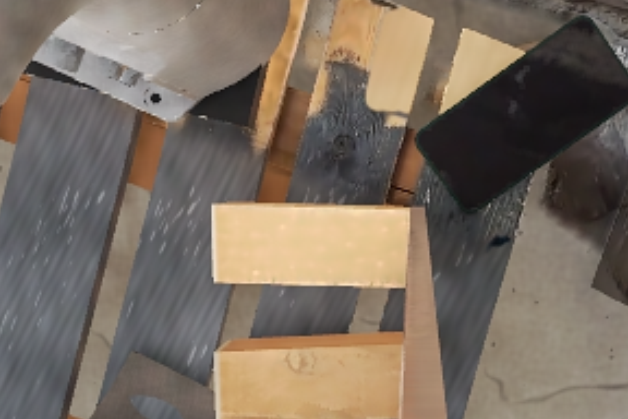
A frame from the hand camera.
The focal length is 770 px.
the depth at the black smartphone at pixel (x=474, y=175)?
The depth is 61.7 cm.

Report the longest visible dimension of the black smartphone at pixel (x=474, y=175).
16.9 cm.

To pick up the black smartphone at pixel (x=474, y=175), how wide is it across?
About 8.0 cm.

